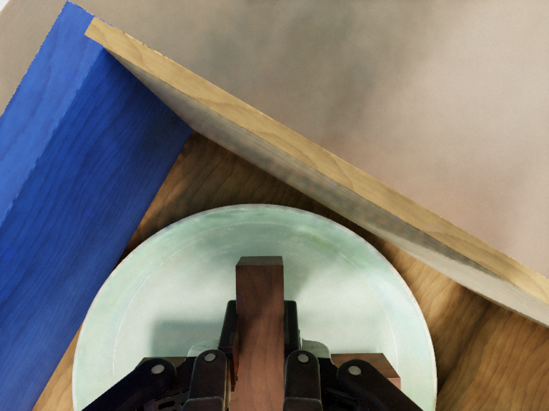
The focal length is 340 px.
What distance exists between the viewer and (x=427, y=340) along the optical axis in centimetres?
17.2

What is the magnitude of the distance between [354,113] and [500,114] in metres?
0.085

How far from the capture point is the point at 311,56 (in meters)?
0.197

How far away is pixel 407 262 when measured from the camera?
193mm

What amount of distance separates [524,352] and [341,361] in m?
0.085

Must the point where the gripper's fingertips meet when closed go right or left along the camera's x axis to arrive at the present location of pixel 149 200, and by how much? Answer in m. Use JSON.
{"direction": "left", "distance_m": 0.062}

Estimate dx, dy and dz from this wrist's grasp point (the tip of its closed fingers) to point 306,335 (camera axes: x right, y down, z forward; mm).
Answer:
(24, 16, 17)

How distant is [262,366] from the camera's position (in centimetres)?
15.5

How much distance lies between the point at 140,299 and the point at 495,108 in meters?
0.229

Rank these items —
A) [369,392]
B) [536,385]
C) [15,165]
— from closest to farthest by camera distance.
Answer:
[15,165] → [369,392] → [536,385]

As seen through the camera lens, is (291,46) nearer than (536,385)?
No

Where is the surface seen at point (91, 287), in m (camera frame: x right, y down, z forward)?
(-0.094, 0.042, 0.175)

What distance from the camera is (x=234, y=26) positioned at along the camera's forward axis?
7.72 inches

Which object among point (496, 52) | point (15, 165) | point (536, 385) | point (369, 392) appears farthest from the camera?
point (496, 52)

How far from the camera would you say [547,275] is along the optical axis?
20.0 cm

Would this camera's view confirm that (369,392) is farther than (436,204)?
No

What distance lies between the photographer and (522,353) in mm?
160

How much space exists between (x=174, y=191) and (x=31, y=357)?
100 millimetres

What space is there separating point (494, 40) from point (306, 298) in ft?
0.595

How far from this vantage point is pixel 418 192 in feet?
0.652

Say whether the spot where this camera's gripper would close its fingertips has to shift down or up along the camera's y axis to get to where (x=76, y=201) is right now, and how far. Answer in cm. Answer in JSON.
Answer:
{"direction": "up", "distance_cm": 5.8}

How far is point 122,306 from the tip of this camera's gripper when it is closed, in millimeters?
78

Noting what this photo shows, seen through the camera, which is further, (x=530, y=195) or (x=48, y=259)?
(x=530, y=195)

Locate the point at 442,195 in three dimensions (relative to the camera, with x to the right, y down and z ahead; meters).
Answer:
(0.099, -0.006, 0.199)

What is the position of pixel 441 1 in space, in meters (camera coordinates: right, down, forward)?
(0.095, -0.116, 0.192)

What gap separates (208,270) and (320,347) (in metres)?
0.077

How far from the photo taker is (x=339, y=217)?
19.2 cm
